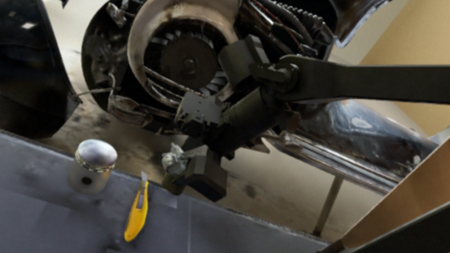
Prompt: How about the silver piston, does it exceed 3cm across?
Response: Yes.

Prompt: The silver piston — how long is it? Tell me briefly.
Response: close to 8.4cm

Prompt: Let me check the distance from the silver piston located at 94,159 to the yellow utility knife located at 136,211. Tell me briefly.
Response: Roughly 10.0cm.

Prompt: What distance is the silver piston from the camera at? Tell me briefly.
Response: 46.9cm.

